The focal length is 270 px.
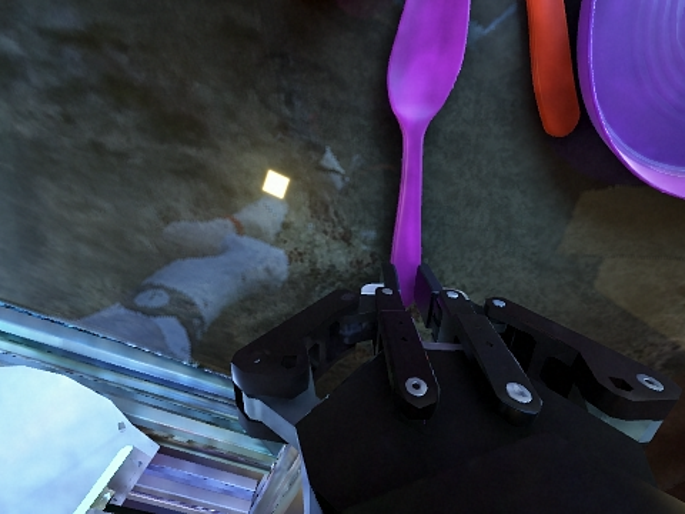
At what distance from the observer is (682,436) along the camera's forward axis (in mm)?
228

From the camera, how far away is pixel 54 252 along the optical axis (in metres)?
0.188

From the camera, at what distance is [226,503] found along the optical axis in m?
0.340

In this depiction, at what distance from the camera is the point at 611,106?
0.128 meters

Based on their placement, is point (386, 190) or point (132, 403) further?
point (132, 403)

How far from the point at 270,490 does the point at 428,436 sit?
1.152ft

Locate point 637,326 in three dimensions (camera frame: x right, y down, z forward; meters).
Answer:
(0.209, 0.049, 0.184)

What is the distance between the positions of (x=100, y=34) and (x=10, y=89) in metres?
0.061

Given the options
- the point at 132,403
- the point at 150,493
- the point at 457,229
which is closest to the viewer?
the point at 457,229

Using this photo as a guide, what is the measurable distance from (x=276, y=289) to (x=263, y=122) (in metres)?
0.104

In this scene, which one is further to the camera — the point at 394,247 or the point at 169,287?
the point at 169,287

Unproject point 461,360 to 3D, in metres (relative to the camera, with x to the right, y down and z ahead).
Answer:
(0.040, 0.034, 0.088)

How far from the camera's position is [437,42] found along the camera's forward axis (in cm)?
11.9

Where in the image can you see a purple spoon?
(441, 43)

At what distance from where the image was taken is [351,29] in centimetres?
12.6

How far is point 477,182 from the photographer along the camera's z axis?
0.151 m

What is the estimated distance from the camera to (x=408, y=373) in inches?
2.82

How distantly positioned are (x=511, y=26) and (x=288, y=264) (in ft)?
0.553

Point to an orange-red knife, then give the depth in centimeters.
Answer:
(554, 93), 12.5 centimeters
